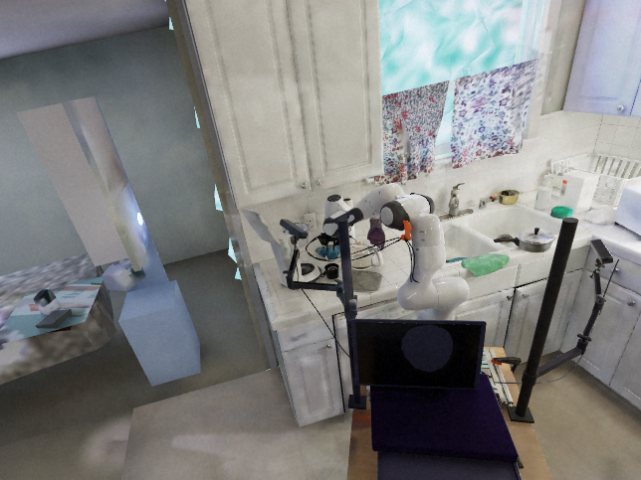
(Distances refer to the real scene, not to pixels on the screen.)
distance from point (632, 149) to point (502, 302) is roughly 1.27m
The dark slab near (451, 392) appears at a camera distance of 1.16m.
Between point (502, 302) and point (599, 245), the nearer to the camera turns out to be point (599, 245).
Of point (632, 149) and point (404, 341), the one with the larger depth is point (632, 149).
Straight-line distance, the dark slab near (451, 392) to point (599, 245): 0.93m.
